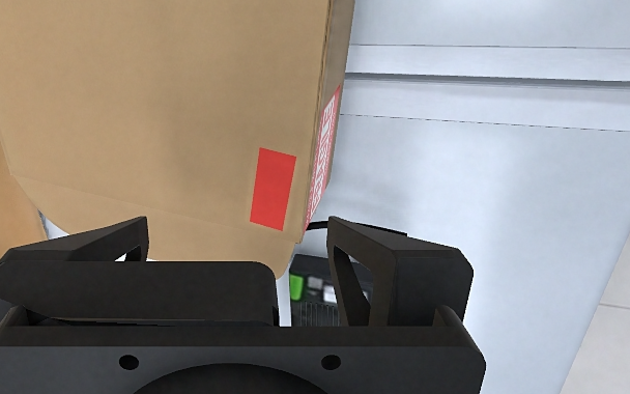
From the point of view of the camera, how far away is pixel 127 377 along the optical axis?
9.2 centimetres

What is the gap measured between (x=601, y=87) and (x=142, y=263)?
259 mm

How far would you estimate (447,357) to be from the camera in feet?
0.325

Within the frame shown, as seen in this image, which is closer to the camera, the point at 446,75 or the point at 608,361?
the point at 446,75

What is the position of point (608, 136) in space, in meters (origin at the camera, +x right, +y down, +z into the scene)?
(0.156, -0.034, 0.282)

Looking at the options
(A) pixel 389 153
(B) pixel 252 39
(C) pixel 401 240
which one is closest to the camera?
(C) pixel 401 240

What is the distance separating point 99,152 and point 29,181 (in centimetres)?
7.2

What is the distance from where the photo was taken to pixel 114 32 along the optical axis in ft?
0.716

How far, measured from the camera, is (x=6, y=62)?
0.241 meters

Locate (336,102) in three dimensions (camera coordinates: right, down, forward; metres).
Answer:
(0.011, -0.055, 0.272)

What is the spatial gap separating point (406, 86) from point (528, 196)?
0.103 metres

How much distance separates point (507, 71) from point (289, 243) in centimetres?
15.2

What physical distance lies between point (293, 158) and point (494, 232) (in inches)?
6.33

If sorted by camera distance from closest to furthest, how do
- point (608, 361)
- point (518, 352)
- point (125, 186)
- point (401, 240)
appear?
point (401, 240), point (125, 186), point (518, 352), point (608, 361)

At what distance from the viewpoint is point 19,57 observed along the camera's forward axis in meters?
0.237

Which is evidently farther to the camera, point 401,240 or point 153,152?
point 153,152

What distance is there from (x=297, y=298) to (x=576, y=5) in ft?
0.834

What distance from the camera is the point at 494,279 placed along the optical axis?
35.2 cm

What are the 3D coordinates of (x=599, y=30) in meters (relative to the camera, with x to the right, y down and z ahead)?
(0.138, -0.083, 0.252)

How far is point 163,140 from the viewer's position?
9.82 inches

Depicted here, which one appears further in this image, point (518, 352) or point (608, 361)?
point (608, 361)

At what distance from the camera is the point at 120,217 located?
29.8 cm

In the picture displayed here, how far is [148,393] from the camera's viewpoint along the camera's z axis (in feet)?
0.296
